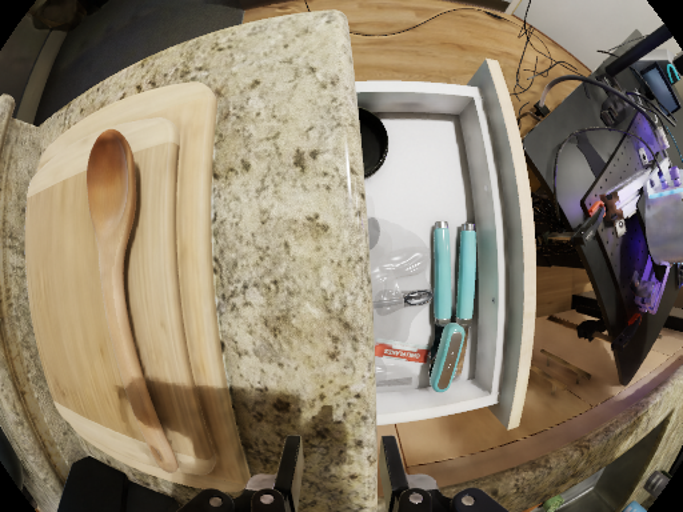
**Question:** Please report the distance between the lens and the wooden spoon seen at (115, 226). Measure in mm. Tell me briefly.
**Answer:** Roughly 162 mm.

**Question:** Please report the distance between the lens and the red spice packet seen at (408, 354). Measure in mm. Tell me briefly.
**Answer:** Roughly 332 mm.

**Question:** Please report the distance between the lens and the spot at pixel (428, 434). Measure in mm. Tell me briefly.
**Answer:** Roughly 404 mm.

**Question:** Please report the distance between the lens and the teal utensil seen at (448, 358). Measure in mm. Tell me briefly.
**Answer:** Roughly 289 mm.

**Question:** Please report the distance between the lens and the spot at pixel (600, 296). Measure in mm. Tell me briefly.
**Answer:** Roughly 320 mm.

